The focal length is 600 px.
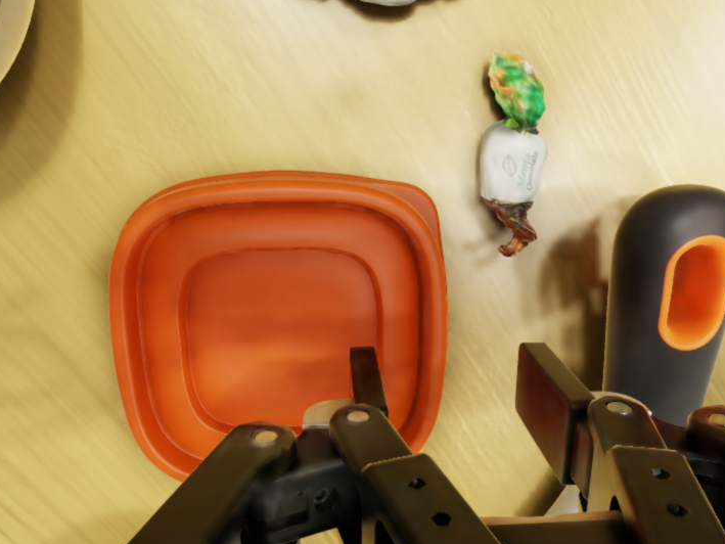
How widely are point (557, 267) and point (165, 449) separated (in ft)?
0.499

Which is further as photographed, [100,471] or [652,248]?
[100,471]

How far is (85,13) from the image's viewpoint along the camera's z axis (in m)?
0.181

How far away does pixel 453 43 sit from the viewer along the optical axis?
7.49 inches

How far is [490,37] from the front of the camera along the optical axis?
0.625ft

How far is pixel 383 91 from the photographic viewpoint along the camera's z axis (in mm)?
193

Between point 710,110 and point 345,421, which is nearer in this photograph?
point 345,421

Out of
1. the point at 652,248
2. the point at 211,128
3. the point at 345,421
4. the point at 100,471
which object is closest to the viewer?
the point at 345,421

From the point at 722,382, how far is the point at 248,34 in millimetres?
212

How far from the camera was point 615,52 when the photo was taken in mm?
194

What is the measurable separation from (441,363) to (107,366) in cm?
11.6

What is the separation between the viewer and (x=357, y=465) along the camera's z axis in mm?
107

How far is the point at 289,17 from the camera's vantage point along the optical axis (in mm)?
185

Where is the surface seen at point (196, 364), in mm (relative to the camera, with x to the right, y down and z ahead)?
(-57, 32, 207)

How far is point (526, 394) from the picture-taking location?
0.537ft

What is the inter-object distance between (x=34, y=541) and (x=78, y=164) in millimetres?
146

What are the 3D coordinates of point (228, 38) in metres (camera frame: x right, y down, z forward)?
(-0.041, -0.072, 0.186)
